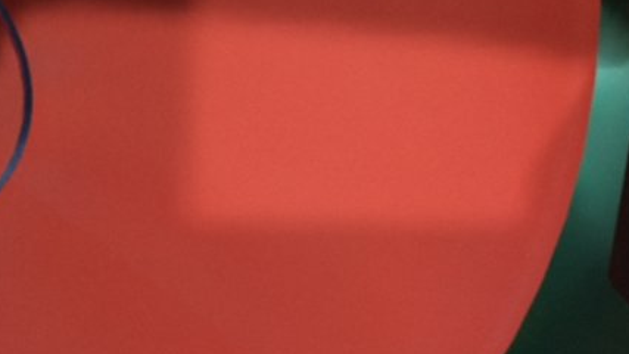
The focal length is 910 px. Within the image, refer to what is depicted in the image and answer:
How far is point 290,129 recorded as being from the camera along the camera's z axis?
4.34 inches

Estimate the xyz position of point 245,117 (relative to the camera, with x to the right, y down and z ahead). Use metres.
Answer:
(-0.008, -0.007, 0.110)

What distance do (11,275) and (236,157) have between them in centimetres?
3.5

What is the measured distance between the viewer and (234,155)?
0.368ft

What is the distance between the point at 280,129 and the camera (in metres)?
0.110

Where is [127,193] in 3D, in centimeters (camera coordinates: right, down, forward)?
(-2.4, 0.2, 11.5)

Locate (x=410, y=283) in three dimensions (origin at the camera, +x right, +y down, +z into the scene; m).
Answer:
(0.012, 0.013, 0.116)

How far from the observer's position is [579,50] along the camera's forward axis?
101mm

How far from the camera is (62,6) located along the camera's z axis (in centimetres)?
10.6

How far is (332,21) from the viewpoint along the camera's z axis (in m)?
0.104

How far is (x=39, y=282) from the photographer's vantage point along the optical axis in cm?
11.9

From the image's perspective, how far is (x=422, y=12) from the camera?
0.338 feet

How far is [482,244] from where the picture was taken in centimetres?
11.2

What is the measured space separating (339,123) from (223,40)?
0.017m
